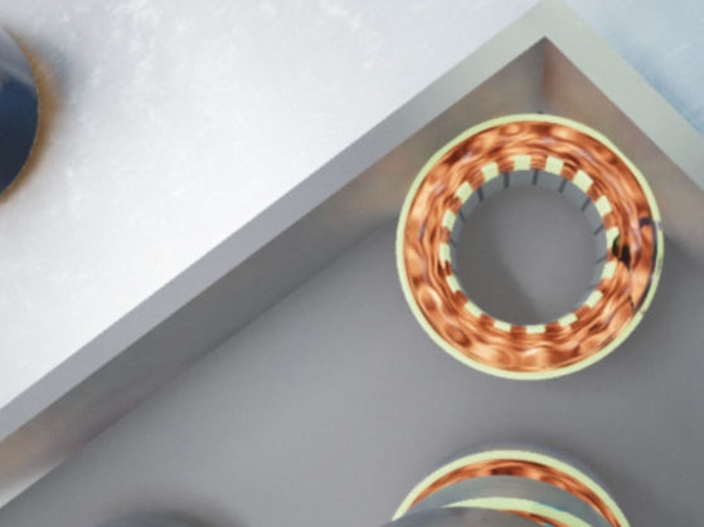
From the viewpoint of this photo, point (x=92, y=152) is 418 mm away.
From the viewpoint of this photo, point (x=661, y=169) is 266 mm away.
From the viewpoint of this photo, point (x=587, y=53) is 261 mm away.
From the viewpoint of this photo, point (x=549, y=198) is 345 mm away.
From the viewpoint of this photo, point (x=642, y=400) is 324 mm away.
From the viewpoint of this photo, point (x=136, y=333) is 292 mm away.
